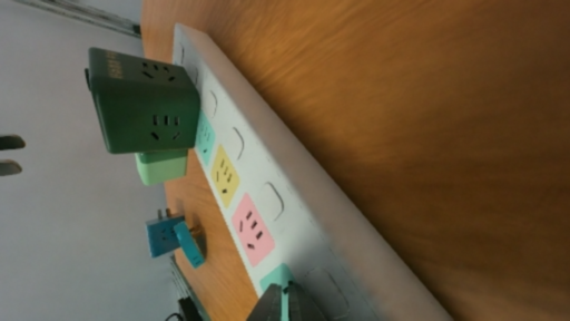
[INFO] the dark green plug at column 163, row 114 distance from point column 2, row 236: 60.6 cm.
[INFO] the light blue plug at column 184, row 237 distance from the light green plug at column 170, row 166: 14.1 cm.
[INFO] point column 313, row 90 distance from point column 138, row 48: 72.5 cm.
[INFO] point column 227, row 202 distance from point column 161, row 134: 7.4 cm.
[INFO] point column 168, row 178 distance from point column 74, row 293: 57.2 cm.
[INFO] depth reading for the light blue plug at column 184, row 237: 24.8 cm.
[INFO] which farther the dark green plug at column 163, row 114 or point column 74, row 293: Point column 74, row 293.
